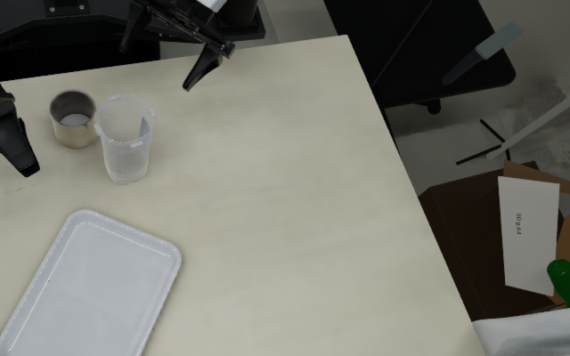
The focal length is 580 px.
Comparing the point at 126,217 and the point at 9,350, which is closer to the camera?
the point at 9,350

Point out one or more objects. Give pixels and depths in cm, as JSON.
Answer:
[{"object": "clear plastic jug", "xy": [134, 119], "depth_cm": 92.4}, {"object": "metal cup", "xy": [68, 111], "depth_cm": 98.6}]

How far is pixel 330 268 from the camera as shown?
1.009 m

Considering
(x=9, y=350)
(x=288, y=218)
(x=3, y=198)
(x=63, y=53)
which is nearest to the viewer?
(x=9, y=350)

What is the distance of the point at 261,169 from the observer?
1052 mm

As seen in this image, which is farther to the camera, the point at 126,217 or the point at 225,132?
the point at 225,132

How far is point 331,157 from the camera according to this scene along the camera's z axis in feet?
3.605

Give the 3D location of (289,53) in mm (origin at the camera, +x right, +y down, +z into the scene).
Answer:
(10, -251, 1172)

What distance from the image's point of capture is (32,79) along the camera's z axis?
1014 mm

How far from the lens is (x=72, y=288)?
2.920 feet

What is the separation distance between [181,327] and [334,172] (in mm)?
397

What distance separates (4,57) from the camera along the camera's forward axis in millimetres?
1393

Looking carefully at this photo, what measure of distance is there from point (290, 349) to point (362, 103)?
50.6cm

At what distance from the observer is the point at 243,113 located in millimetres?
1090

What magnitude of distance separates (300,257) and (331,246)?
6.3cm

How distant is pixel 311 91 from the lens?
1.148m

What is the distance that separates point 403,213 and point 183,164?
1.365 feet

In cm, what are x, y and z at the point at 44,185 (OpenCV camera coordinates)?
(-39.1, 1.2, 94.5)
